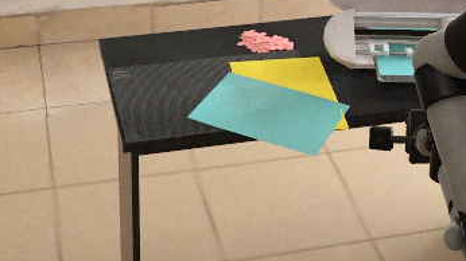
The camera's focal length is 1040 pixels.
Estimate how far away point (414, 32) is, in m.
2.47
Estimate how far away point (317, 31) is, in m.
2.57
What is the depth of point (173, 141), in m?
2.14
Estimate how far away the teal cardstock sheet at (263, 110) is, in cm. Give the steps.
True size ≈ 29.1 cm
Endpoints: (209, 94), (332, 131)
Size in the image = √((332 - 209)² + (131 - 94)²) = 128 px
Distance = focal length · true size / size in the image = 1040 · 29.1 / 128 = 236.4 cm
